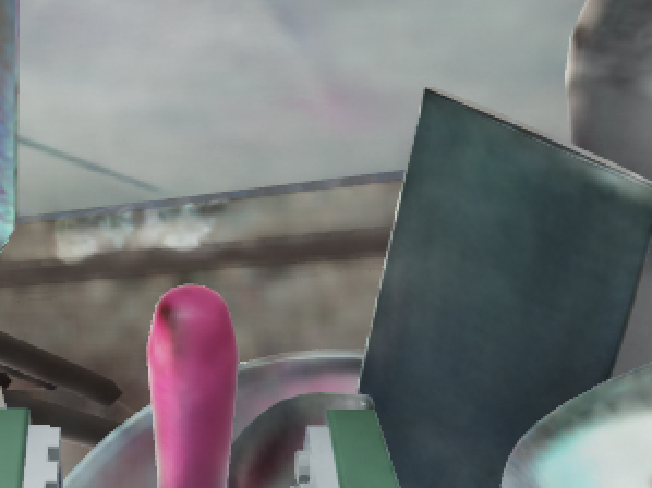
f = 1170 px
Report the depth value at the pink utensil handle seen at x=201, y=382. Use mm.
125 millimetres
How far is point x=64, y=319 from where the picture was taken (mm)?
284 millimetres
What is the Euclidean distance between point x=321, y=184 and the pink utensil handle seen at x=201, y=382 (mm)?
114 millimetres
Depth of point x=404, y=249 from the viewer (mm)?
121 millimetres
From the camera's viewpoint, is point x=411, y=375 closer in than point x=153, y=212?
yes
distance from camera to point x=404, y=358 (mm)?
127 millimetres
